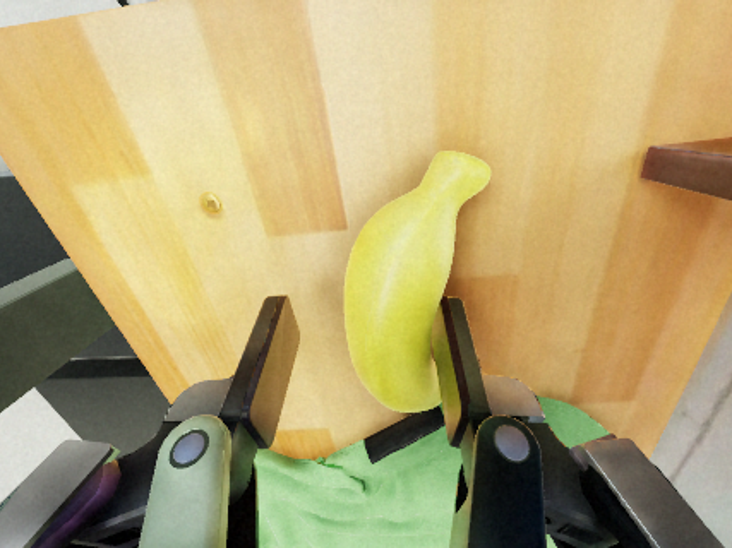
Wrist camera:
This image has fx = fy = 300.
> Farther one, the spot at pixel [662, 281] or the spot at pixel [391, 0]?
The spot at pixel [662, 281] is more distant.
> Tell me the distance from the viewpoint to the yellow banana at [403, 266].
It's roughly 75 mm from the lens.
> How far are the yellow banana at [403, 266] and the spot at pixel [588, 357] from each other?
That's roughly 105 mm.
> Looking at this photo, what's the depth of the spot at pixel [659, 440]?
144 mm.
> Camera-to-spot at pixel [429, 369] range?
I'd say 96 mm.
